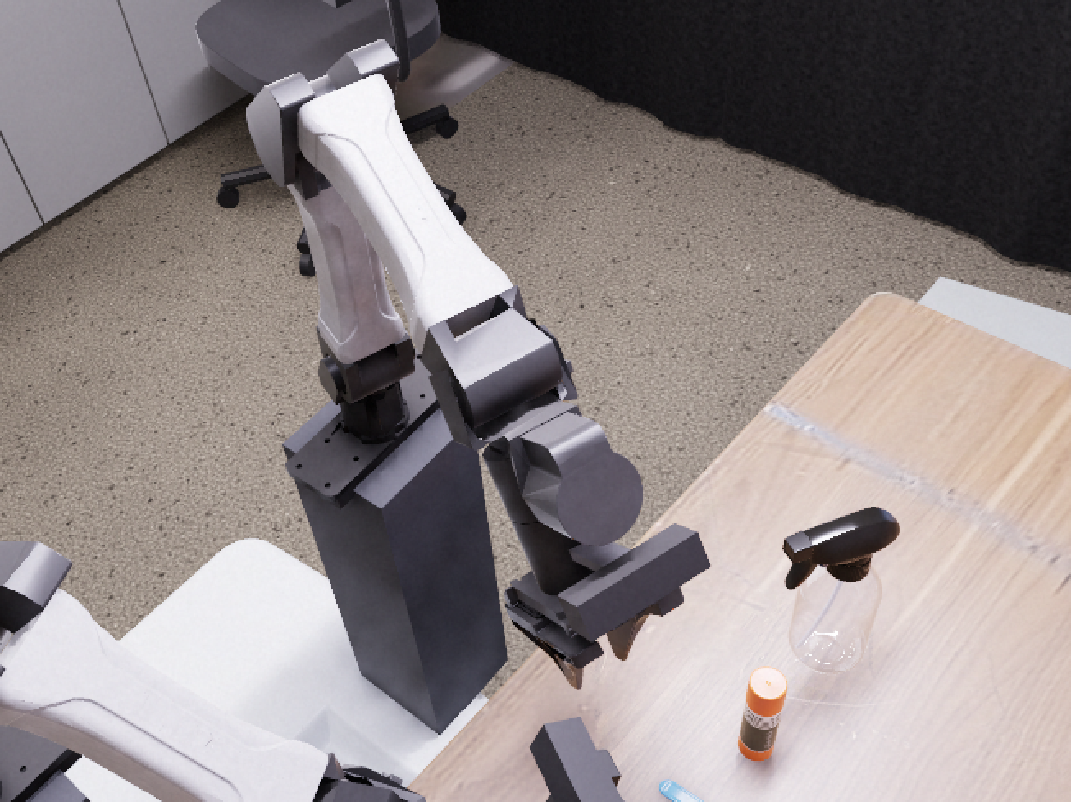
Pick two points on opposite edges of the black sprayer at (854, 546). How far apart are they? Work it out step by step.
True size ≈ 8.0 cm
Edges: (790, 568), (900, 532)
Size in pixels = √((900 - 790)² + (568 - 532)²) = 116 px
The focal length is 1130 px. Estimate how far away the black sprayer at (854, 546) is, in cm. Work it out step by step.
Distance from the camera = focal length · true size / size in pixels = 1130 · 8.0 / 116 = 77.9 cm
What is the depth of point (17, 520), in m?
2.256
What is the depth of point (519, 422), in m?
0.718
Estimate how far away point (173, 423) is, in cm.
238.0
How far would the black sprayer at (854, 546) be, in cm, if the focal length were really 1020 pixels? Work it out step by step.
Distance from the camera = focal length · true size / size in pixels = 1020 · 8.0 / 116 = 70.3 cm
